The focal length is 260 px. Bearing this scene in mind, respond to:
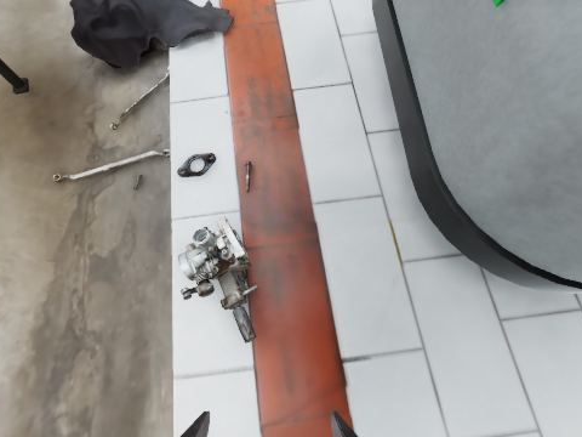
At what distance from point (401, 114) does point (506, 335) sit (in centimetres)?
31.0

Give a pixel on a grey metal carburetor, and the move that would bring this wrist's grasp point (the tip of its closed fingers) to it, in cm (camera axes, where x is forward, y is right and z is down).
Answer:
(227,250), offset (18.2, -6.5, -4.9)

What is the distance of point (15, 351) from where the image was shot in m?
0.352

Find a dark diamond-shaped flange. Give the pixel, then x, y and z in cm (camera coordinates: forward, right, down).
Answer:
(184,166), at (39.6, -16.5, -7.9)

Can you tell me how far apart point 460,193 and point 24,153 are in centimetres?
67.2

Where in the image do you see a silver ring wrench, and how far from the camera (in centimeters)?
(157, 154), 43.9 centimeters

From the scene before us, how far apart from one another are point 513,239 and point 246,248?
0.290 meters

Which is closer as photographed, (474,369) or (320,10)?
(474,369)

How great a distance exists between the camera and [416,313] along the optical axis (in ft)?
1.159

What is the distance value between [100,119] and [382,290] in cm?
56.3

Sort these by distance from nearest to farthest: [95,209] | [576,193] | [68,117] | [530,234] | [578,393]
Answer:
[576,193] → [530,234] → [578,393] → [95,209] → [68,117]

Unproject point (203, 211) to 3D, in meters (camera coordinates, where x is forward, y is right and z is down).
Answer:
(0.381, -0.132, -0.010)

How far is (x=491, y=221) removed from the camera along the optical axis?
260mm

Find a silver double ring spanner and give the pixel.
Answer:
[160,84]

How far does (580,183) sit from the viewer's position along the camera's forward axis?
18.7 cm

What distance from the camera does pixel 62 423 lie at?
33.1 centimetres

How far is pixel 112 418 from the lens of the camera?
0.334 m

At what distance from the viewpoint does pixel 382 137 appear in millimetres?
430

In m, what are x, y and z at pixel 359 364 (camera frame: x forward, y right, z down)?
(0.331, 0.082, 0.180)

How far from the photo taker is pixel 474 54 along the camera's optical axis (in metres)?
0.235

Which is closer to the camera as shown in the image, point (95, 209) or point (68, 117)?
point (95, 209)
